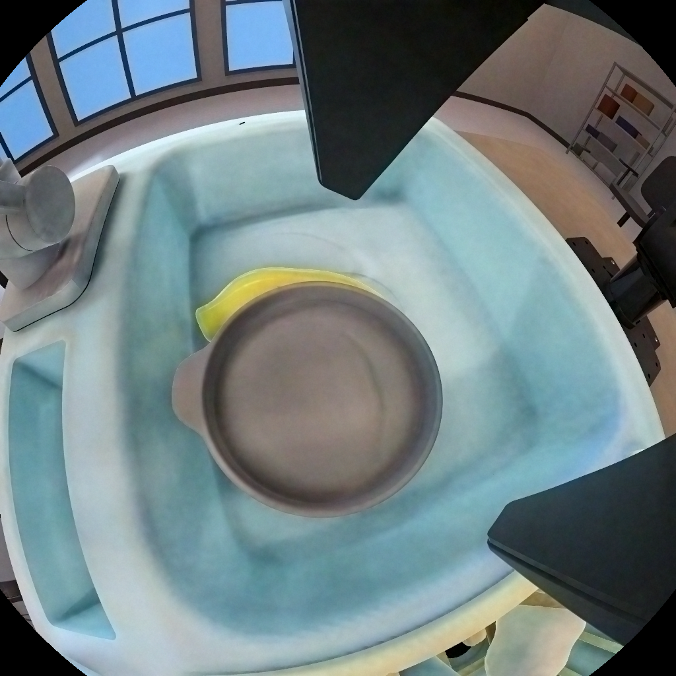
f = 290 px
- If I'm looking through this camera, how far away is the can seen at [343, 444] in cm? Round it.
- Close to 7 cm.
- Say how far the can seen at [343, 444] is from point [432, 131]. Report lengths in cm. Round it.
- Somewhere around 19 cm.
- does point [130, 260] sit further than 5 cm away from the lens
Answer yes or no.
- Yes.
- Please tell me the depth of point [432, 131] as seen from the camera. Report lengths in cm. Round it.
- It's about 15 cm away.
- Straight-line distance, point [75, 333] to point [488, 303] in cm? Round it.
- I'd say 19 cm.
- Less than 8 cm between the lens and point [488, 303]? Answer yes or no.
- No.
